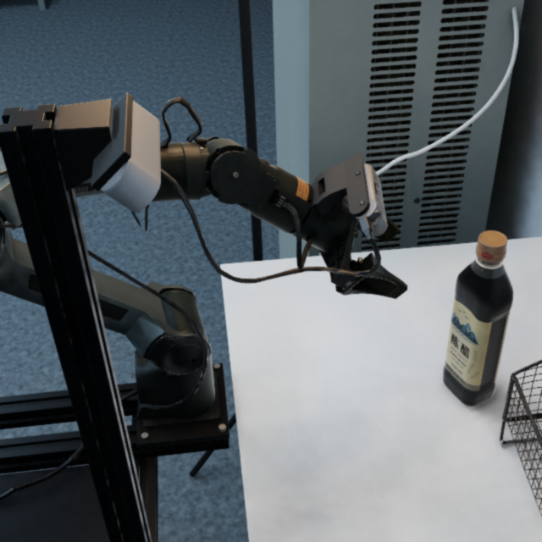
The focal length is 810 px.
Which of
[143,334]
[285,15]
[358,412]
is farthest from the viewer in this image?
[285,15]

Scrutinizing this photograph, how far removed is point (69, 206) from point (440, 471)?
24.88 inches

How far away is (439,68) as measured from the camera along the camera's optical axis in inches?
50.74

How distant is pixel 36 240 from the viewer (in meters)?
0.499

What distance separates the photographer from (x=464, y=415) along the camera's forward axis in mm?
1023

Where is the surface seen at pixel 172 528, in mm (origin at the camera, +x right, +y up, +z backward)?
(-215, -560, -1772)

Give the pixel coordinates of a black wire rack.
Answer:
(509,396)

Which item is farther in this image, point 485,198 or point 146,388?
point 485,198

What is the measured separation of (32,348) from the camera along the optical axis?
2226 millimetres

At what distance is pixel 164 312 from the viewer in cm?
93.2

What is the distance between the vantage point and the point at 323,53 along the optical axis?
4.105 feet

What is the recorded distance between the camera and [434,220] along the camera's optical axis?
4.849 ft

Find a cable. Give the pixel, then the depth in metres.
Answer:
(46, 476), 0.964 metres

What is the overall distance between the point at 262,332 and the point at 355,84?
432 millimetres

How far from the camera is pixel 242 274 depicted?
1.255m

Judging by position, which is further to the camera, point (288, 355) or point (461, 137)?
point (461, 137)

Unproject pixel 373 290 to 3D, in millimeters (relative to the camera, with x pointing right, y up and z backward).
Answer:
(111, -21, -884)

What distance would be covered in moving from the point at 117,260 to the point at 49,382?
521 millimetres

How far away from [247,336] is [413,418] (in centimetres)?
26.4

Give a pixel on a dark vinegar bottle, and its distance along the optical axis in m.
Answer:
(478,312), 0.935 m
